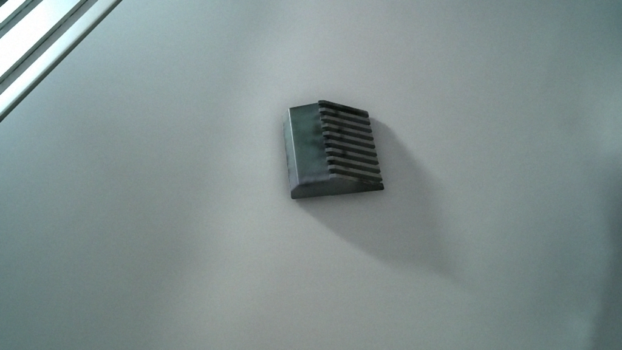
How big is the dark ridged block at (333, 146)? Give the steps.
Real span ≈ 4.4 cm
Endpoints: (285, 152), (374, 142)
Span in pixels = √((374 − 285)² + (152 − 142)²) = 90 px
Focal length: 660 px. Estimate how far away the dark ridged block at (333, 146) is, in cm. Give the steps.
Distance from the camera = focal length × real span ÷ span in pixels = 660 × 4.4 ÷ 90 = 32.3 cm
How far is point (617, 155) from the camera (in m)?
0.319
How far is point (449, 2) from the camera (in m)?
0.385
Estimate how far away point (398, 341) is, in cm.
26.9
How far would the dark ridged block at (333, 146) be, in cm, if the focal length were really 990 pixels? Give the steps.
Distance from the camera = focal length × real span ÷ span in pixels = 990 × 4.4 ÷ 90 = 48.4 cm
